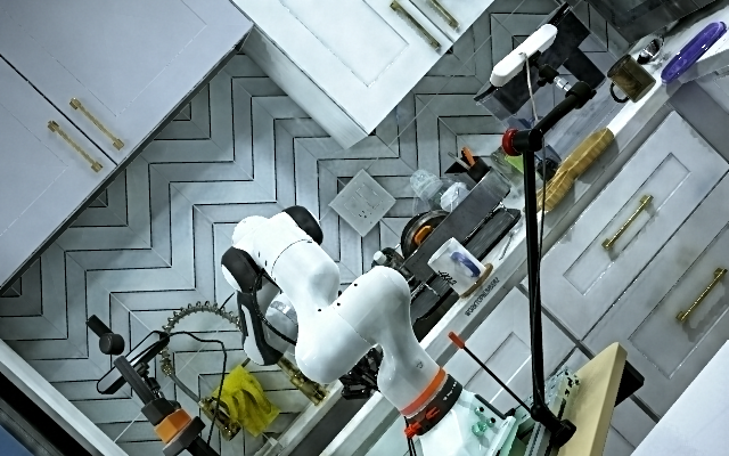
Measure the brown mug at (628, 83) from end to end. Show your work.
True size ≈ 10.2 cm
Edges: (611, 66), (642, 97)
Apparent size = √((642 - 611)² + (97 - 66)²) = 44 px
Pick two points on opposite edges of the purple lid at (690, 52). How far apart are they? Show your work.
True size ≈ 17.8 cm
Edges: (661, 82), (722, 21)
Apparent size = √((722 - 661)² + (82 - 21)²) = 86 px
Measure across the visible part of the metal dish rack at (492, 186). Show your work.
True size ≈ 29.7 cm
Edges: (410, 270), (499, 173)
Apparent size = √((499 - 410)² + (270 - 173)²) = 132 px
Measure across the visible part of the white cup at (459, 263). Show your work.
True size ≈ 7.9 cm
Edges: (443, 280), (469, 253)
Apparent size = √((469 - 443)² + (280 - 253)²) = 37 px
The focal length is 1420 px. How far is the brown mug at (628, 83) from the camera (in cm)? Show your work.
Depth = focal length · true size / apparent size = 1420 · 10.2 / 44 = 329.2 cm
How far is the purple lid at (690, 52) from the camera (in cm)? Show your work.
Depth = focal length · true size / apparent size = 1420 · 17.8 / 86 = 293.9 cm
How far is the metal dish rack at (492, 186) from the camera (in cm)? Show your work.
Depth = focal length · true size / apparent size = 1420 · 29.7 / 132 = 319.5 cm
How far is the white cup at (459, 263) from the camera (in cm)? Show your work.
Depth = focal length · true size / apparent size = 1420 · 7.9 / 37 = 303.2 cm
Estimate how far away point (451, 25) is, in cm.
333.2
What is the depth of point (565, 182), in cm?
300.7
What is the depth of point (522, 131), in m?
2.448
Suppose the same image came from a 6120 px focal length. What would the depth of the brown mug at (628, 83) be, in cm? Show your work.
Depth = focal length · true size / apparent size = 6120 · 10.2 / 44 = 1418.7 cm
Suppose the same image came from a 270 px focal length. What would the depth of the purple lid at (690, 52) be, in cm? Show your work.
Depth = focal length · true size / apparent size = 270 · 17.8 / 86 = 55.9 cm
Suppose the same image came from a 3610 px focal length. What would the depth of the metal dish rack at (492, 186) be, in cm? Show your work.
Depth = focal length · true size / apparent size = 3610 · 29.7 / 132 = 812.2 cm
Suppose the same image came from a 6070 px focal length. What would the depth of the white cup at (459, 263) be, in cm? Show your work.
Depth = focal length · true size / apparent size = 6070 · 7.9 / 37 = 1296.0 cm
